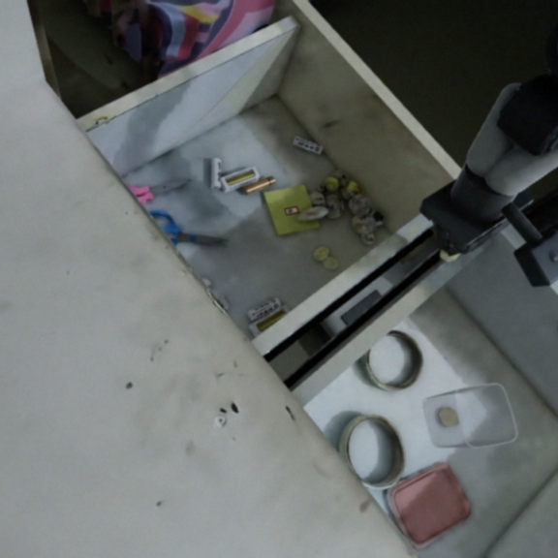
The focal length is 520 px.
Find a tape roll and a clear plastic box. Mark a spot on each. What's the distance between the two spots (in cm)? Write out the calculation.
Tape roll: pixel (392, 479), depth ≈ 69.0 cm
Clear plastic box: pixel (444, 415), depth ≈ 69.2 cm
Difference across the image ≈ 10.9 cm
Depth difference = 69.2 − 69.0 = 0.2 cm
Total distance = √(difference across the image² + depth difference²) = √(10.9² + 0.2²) = 10.9 cm
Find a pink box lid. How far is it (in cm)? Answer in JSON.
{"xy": [424, 517], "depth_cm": 69.7}
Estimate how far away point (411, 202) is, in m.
0.778
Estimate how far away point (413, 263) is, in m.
0.856
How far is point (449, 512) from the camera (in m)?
0.705
